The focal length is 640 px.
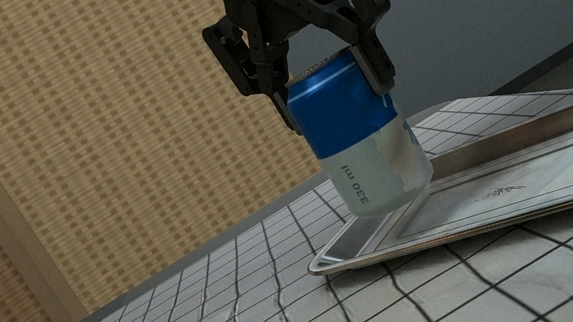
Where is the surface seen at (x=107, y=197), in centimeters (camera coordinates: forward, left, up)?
(118.1, 32.9, -6.6)

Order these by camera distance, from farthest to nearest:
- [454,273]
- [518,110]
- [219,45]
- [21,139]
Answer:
[21,139]
[518,110]
[219,45]
[454,273]

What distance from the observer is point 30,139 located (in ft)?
3.780

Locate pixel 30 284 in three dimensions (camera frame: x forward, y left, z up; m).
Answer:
(1.141, 0.454, -0.219)

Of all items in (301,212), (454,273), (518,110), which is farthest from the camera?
(301,212)

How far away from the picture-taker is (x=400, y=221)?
1.635ft

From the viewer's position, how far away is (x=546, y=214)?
0.362 m

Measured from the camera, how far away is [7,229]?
114.0cm

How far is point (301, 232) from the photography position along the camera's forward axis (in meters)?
0.648

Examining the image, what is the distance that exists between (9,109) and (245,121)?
0.424 m

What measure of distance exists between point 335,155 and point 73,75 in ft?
2.805

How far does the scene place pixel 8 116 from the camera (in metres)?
1.144

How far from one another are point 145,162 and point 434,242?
2.907ft

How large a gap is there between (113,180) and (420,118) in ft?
1.969

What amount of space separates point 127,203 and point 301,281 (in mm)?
749

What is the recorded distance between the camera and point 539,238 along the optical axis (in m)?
0.348

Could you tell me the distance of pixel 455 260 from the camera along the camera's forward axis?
1.252 feet

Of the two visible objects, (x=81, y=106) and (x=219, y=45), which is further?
(x=81, y=106)

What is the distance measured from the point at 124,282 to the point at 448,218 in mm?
868

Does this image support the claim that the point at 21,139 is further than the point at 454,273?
Yes

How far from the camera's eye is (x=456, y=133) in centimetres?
67.1

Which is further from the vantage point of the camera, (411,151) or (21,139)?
(21,139)

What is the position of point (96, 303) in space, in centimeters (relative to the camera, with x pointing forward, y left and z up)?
(118.0, 34.8, -26.2)
